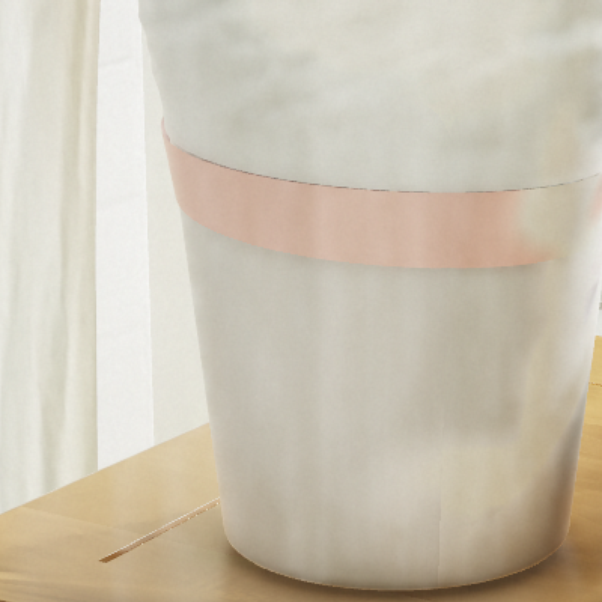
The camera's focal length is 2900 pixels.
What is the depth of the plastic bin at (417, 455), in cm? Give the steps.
True size ≈ 16.6 cm
Edge pixels: (206, 399), (586, 395)
Size in the image = sqrt((586 - 206)^2 + (399 - 395)^2) = 380 px
Depth = focal length * true size / size in the image = 2900 * 16.6 / 380 = 126.7 cm
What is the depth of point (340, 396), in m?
1.217
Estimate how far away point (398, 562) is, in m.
1.247
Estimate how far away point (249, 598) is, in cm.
125.1
